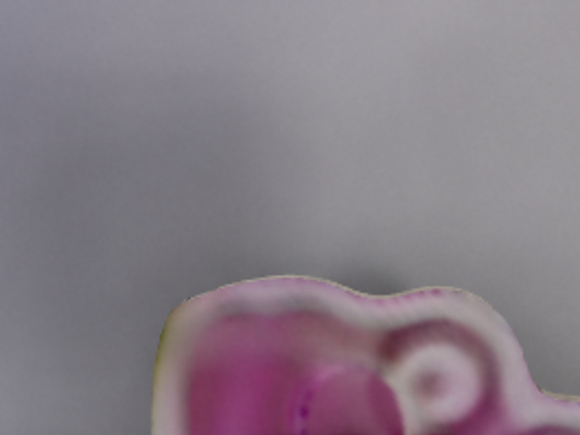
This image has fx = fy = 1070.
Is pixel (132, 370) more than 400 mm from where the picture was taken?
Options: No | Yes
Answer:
No
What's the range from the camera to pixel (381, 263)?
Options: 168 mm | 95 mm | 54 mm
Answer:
168 mm
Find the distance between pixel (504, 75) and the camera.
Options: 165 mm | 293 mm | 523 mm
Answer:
165 mm
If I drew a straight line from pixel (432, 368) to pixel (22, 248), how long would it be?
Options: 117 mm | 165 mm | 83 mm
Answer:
83 mm
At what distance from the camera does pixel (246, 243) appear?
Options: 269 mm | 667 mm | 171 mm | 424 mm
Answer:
171 mm
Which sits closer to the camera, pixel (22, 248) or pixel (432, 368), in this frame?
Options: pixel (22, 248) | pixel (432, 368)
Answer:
pixel (432, 368)
